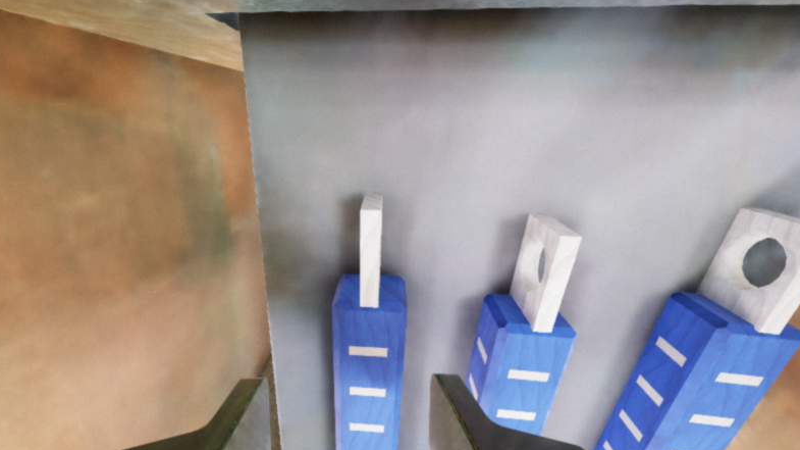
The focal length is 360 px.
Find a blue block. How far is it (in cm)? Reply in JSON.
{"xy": [370, 443], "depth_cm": 11.9}
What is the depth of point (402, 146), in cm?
10.0
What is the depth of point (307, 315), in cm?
12.5
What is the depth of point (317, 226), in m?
0.11
